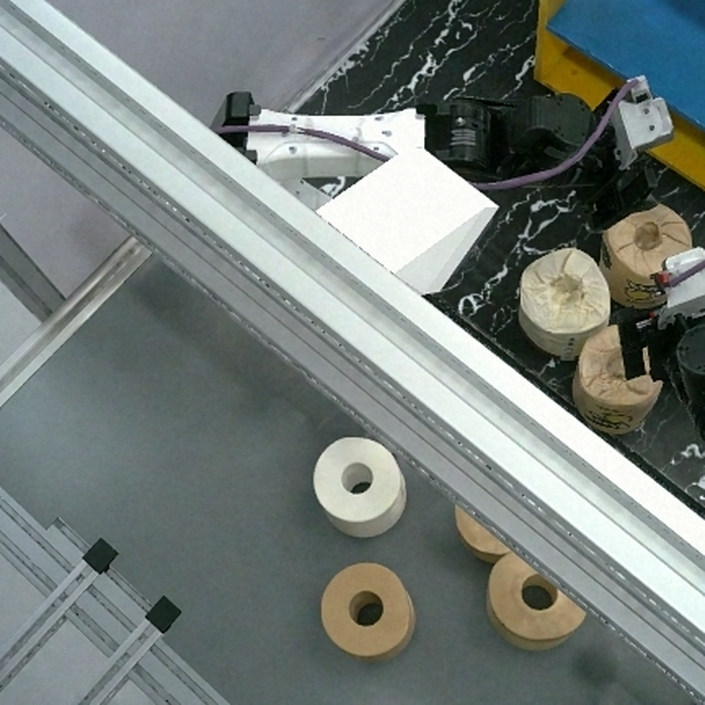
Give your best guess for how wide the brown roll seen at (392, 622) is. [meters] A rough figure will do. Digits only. 0.1
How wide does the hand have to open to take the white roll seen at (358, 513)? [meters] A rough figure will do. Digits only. 0.1
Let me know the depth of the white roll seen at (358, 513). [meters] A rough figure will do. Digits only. 1.5
